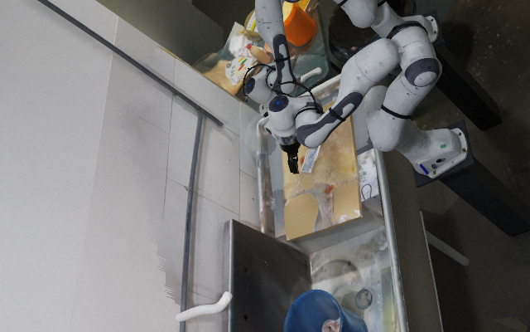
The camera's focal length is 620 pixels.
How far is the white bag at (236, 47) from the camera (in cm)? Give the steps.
Actual size ≈ 18.9 cm
Edges: (232, 58), (245, 29)
Size in the image = sqrt((245 - 232)^2 + (58 - 29)^2) = 32 px
Depth = focal length * actual size / size in the image = 620 * 18.9 / 32 = 366.2 cm
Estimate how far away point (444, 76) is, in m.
2.798
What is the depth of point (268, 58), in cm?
346.4
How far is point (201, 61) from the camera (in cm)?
385.0
